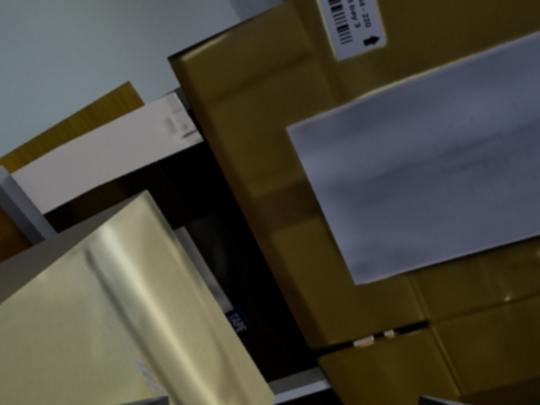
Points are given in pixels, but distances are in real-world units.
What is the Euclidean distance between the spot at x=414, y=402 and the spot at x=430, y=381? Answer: 43 mm
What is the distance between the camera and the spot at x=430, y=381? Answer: 666 mm
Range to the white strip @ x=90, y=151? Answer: 631 mm
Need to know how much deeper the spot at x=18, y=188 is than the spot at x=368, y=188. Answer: 112 mm
